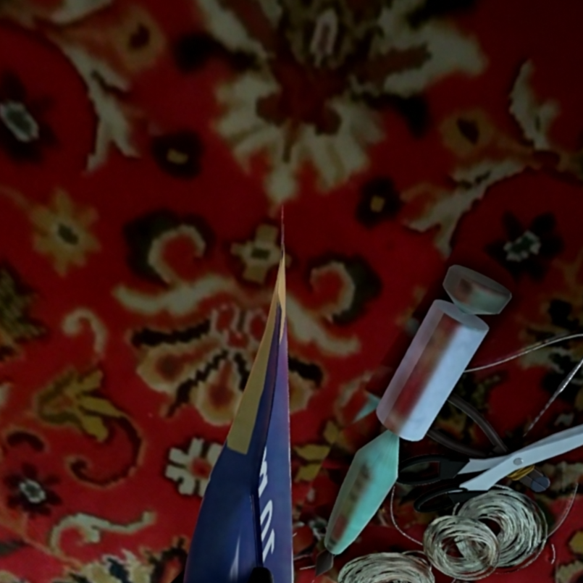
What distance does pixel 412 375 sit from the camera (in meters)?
0.243

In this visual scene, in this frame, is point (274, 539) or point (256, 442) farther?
point (274, 539)

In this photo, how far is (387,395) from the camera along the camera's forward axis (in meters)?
0.257

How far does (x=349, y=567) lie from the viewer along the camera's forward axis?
0.303 meters

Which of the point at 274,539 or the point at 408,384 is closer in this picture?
the point at 274,539

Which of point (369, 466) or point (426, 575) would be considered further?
point (426, 575)

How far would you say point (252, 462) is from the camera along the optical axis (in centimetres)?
7.7

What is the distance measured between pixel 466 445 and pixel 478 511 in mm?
52

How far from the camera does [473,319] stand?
241 millimetres

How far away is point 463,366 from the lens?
23.6 cm

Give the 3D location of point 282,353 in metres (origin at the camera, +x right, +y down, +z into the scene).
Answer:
(-0.002, 0.017, 0.119)

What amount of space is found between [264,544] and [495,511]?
251mm

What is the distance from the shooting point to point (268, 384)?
0.077 meters

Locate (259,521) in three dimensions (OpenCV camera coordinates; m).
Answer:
(-0.006, 0.040, 0.078)

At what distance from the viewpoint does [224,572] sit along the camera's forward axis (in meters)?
0.070

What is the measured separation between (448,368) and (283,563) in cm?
14.5
